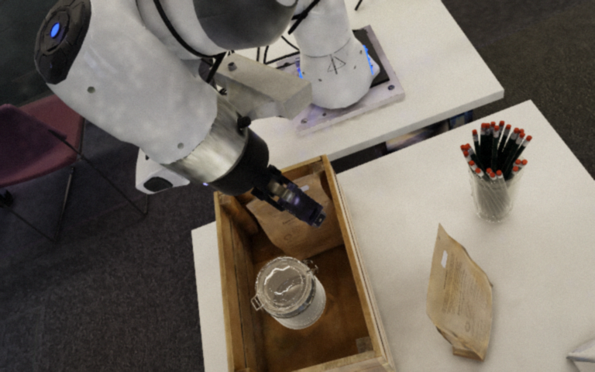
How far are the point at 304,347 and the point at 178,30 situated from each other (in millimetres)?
577

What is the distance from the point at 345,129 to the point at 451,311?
484 mm

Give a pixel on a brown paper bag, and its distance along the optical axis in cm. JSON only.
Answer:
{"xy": [448, 310], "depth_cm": 60.5}

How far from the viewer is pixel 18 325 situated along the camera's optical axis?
1963 mm

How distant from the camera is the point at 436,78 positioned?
98.5cm

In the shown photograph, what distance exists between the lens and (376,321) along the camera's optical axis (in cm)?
67.6

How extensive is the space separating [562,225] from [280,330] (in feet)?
1.655

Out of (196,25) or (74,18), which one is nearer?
(74,18)

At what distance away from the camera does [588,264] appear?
2.334 feet

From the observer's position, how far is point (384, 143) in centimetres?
108.4

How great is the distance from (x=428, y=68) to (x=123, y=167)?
1.736 metres

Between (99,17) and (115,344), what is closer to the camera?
(99,17)

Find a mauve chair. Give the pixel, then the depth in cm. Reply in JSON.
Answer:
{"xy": [28, 143], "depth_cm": 161.8}

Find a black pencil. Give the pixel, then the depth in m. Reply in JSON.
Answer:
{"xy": [509, 160], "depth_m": 0.700}

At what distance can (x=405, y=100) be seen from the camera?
979mm

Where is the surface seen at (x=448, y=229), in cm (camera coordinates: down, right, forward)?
(7.7, 26.6, 81.3)

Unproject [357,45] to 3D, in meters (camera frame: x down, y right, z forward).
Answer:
(-0.288, 0.123, 0.941)

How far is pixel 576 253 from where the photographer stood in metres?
0.725

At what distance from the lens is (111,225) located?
6.902 feet

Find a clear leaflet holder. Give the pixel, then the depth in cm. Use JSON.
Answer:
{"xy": [588, 349], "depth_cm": 60.8}

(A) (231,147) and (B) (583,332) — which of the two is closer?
(A) (231,147)

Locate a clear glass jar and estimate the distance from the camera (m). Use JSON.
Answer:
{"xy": [296, 297], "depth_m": 0.717}
